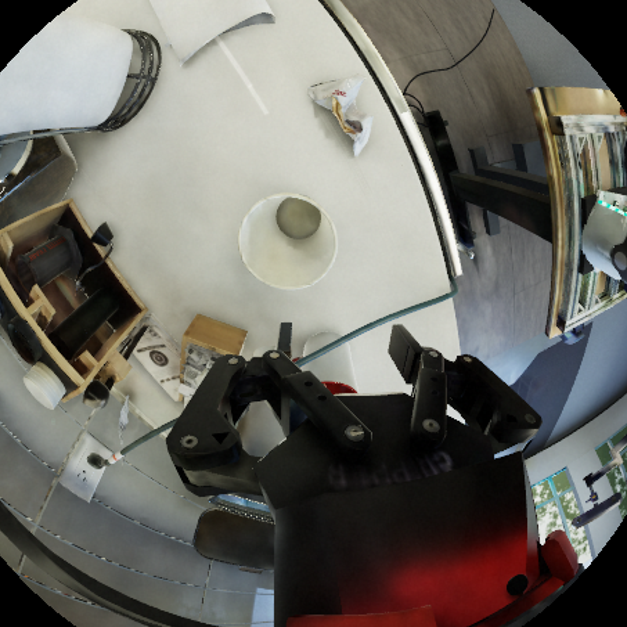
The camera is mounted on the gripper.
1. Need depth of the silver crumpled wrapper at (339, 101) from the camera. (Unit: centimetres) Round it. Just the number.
21
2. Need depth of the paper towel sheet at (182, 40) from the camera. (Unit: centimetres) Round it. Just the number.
17
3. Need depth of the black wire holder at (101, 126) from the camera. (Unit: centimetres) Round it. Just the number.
21
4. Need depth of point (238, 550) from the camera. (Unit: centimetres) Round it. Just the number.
34
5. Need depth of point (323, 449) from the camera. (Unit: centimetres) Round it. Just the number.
7
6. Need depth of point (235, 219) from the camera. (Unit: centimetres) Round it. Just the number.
32
